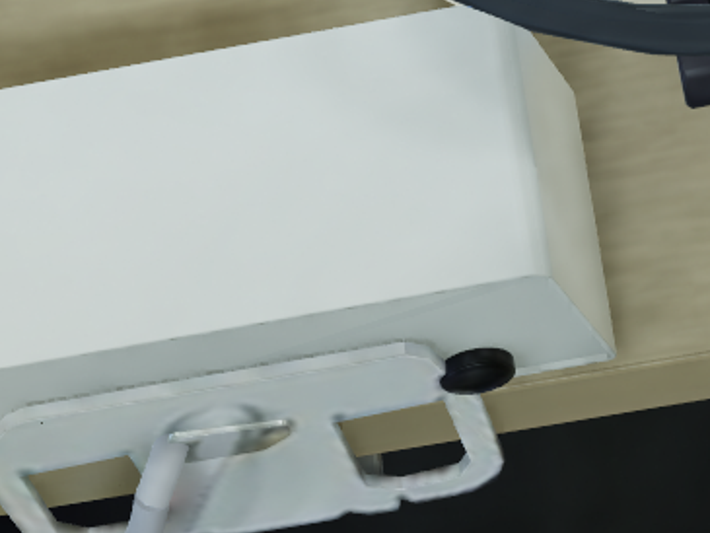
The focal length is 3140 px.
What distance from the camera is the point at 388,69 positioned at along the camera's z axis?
0.749 meters

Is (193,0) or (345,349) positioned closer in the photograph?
(345,349)

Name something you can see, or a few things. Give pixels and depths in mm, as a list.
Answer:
- white box (298,211): 736 mm

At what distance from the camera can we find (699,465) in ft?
5.075

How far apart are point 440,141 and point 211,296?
65 mm

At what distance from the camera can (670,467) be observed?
1549 millimetres

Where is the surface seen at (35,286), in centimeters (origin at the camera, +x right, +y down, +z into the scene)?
(-7.5, 0.5, 74.0)

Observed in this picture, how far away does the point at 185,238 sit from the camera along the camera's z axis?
738 mm

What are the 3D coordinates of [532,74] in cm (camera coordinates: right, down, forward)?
(4.3, -4.6, 75.7)

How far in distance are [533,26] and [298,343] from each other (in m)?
0.256

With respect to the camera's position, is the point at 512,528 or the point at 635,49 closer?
the point at 635,49

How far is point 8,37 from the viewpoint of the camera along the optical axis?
83.7cm

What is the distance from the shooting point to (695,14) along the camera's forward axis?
479mm

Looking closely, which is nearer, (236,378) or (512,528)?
(236,378)

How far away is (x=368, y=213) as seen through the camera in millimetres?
733

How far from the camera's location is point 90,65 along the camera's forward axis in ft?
2.721

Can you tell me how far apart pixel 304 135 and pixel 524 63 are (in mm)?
56

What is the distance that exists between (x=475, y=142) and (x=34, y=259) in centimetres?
10.8
